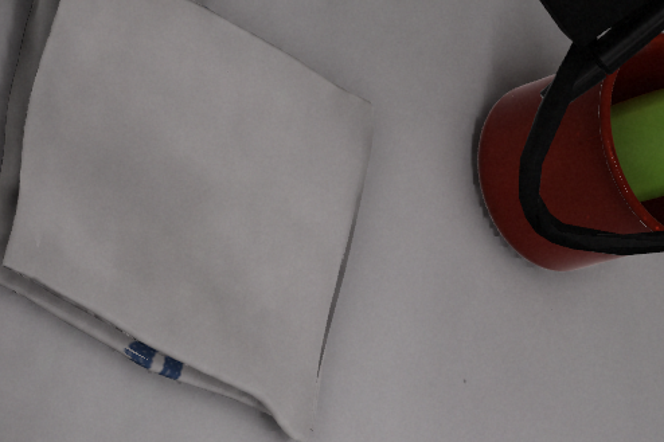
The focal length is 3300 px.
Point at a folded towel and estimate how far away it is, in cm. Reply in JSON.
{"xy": [161, 215], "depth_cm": 123.8}
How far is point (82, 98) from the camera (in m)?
1.218
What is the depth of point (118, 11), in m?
1.232
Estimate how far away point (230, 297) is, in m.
1.255
